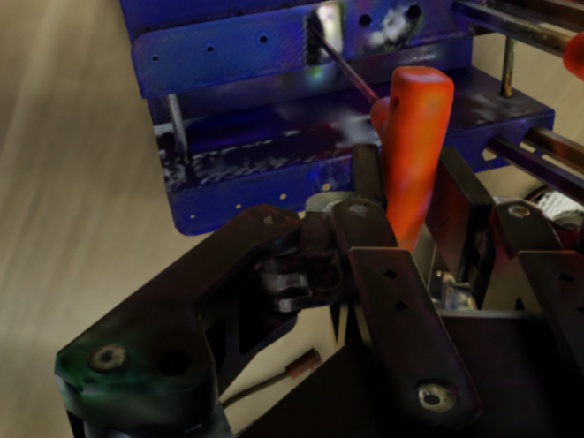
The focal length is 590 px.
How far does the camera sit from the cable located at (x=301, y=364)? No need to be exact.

43 cm

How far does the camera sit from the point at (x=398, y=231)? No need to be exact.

16 cm

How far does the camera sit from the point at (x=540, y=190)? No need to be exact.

41 cm

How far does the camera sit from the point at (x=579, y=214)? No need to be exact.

42 cm

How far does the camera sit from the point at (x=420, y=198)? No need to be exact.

16 cm

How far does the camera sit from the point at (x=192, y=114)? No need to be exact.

32 cm

